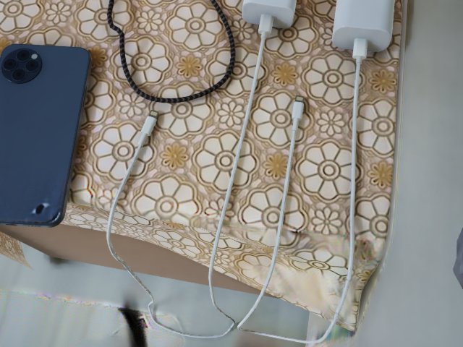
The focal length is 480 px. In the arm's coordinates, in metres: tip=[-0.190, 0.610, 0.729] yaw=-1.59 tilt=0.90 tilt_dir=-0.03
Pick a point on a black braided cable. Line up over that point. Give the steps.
Black braided cable: pixel (214, 86)
Going straight down, the gripper lands at: (224, 333)
Gap right in the picture ≈ -0.005 m
Gap up in the picture ≈ 0.175 m
Picture right, in the arm's axes = (cos(yaw), sin(yaw)) = (cos(-1.59), sin(-1.59)) = (-0.019, -1.000)
Picture up, in the arm's axes = (-sin(yaw), cos(yaw)) = (1.000, -0.019)
Move = gap right × picture right + gap up × picture up = -0.005 × (-0.019, -1.000) + 0.175 × (1.000, -0.019) = (0.175, 0.002) m
New position = tip + move = (-0.190, 0.610) + (0.175, 0.002) = (-0.015, 0.612) m
Distance to move = √(0.175² + 0.002²) = 0.175 m
Lined up to begin with (within 0.02 m)? 0.175 ≥ 0.02, so no
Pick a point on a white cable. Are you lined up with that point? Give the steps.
White cable: pixel (216, 241)
Going straight down, the gripper lands at: (224, 333)
Gap right in the picture ≈ -0.003 m
Gap up in the picture ≈ 0.053 m
Picture right, in the arm's axes = (cos(yaw), sin(yaw)) = (cos(-1.59), sin(-1.59)) = (-0.019, -1.000)
Picture up, in the arm's axes = (-sin(yaw), cos(yaw)) = (1.000, -0.019)
Move = gap right × picture right + gap up × picture up = -0.003 × (-0.019, -1.000) + 0.053 × (1.000, -0.019) = (0.053, 0.002) m
New position = tip + move = (-0.190, 0.610) + (0.053, 0.002) = (-0.137, 0.612) m
Distance to move = √(0.053² + 0.002²) = 0.053 m
Lined up (within 0.02 m)? 0.053 ≥ 0.02, so no
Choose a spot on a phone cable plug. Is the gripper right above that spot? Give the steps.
Phone cable plug: pixel (299, 105)
Going straight down, the gripper lands at: (224, 333)
Gap right in the picture ≈ 0.060 m
Gap up in the picture ≈ 0.158 m
Picture right, in the arm's axes = (cos(yaw), sin(yaw)) = (cos(-1.59), sin(-1.59)) = (-0.019, -1.000)
Picture up, in the arm's axes = (-sin(yaw), cos(yaw)) = (1.000, -0.019)
Move = gap right × picture right + gap up × picture up = 0.060 × (-0.019, -1.000) + 0.158 × (1.000, -0.019) = (0.157, -0.063) m
New position = tip + move = (-0.190, 0.610) + (0.157, -0.063) = (-0.033, 0.547) m
Distance to move = √(0.157² + (-0.063)²) = 0.169 m
Lined up (within 0.02 m)? 0.169 ≥ 0.02, so no
